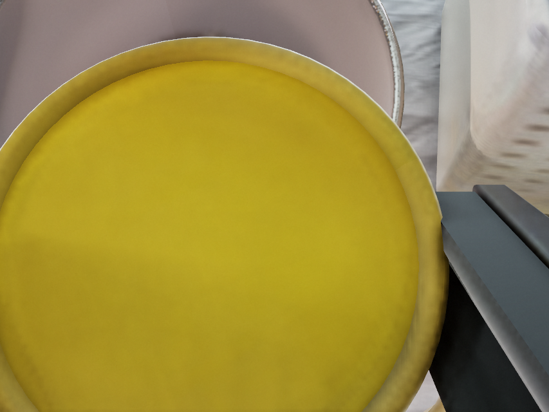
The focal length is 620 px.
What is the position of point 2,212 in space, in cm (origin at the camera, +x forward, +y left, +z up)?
(7.5, 3.3, -0.1)

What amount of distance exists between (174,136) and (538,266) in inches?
1.76

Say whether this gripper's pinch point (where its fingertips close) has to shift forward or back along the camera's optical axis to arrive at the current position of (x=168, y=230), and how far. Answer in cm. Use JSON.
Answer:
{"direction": "back", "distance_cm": 1.8}

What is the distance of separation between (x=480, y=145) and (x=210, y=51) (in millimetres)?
100

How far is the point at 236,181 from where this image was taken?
0.252 feet

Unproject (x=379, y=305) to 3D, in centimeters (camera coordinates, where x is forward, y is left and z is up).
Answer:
(7.3, -1.2, -1.2)

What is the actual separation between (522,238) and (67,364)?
5.3 cm

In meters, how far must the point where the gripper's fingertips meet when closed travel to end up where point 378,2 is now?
0.099

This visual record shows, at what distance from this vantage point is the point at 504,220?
7.5 centimetres

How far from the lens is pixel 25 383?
0.228 ft

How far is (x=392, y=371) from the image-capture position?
71 mm

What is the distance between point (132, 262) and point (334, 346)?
0.084 ft

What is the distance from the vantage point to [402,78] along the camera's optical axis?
158mm

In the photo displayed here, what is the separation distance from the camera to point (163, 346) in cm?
7.1

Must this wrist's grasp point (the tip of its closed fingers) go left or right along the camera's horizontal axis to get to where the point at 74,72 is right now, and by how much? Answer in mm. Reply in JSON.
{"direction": "left", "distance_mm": 57}

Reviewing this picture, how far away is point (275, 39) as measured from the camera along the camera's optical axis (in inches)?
8.30

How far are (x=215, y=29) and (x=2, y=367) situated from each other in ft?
0.541

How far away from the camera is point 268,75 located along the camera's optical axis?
81mm

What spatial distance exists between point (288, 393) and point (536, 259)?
3.0 centimetres

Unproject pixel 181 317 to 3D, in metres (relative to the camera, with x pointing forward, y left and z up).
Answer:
(0.072, 0.011, -0.013)

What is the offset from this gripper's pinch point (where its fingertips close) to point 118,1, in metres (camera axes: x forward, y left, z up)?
(0.107, 0.042, 0.071)

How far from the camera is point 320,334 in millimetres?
72
